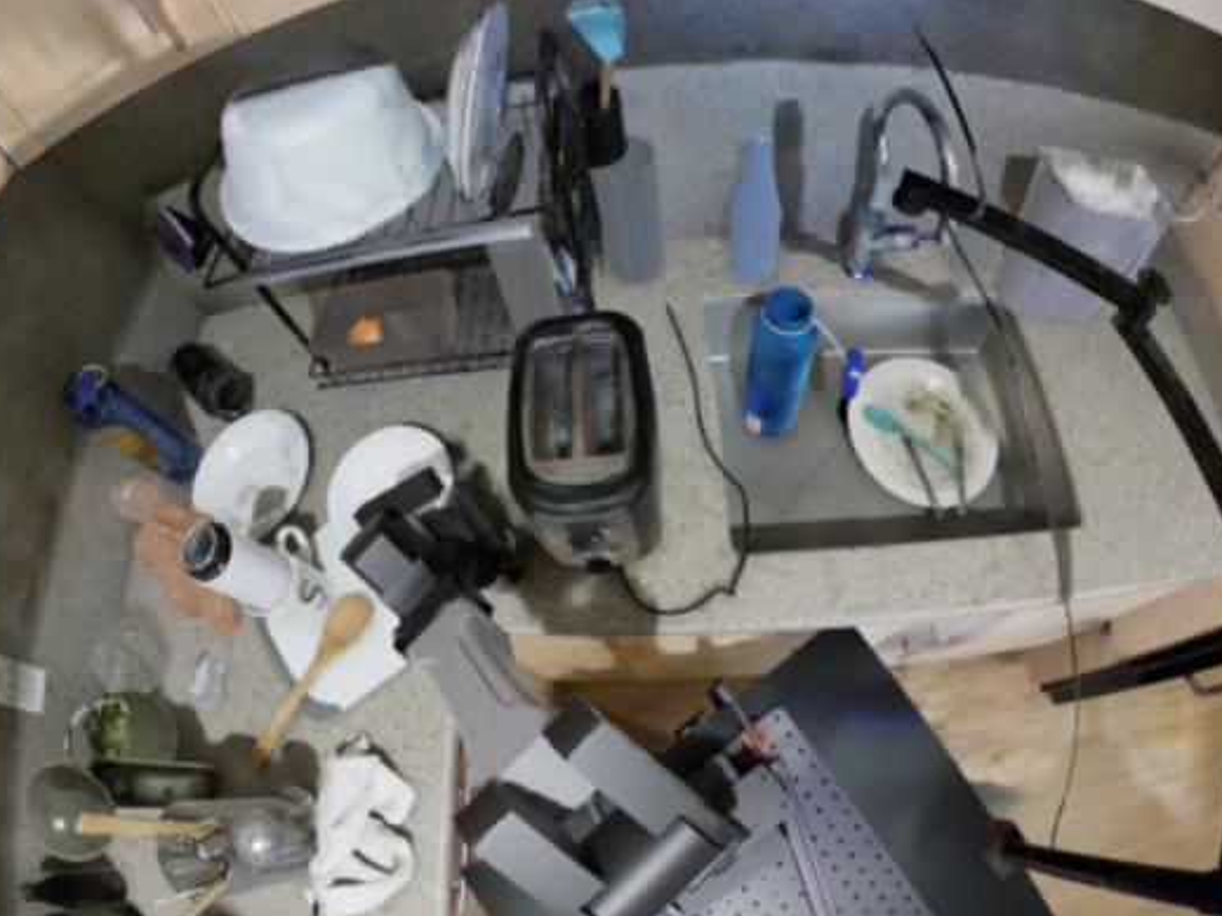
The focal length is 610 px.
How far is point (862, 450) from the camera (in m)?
0.852
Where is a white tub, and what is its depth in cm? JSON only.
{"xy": [314, 121], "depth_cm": 48.5}
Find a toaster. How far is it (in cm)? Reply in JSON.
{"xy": [592, 509], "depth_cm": 56.8}
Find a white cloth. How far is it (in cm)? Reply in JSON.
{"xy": [347, 811], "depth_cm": 63.7}
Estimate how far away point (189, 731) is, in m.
0.764
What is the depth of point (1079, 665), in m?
1.022
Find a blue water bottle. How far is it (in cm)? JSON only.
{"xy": [775, 375], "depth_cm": 76.7}
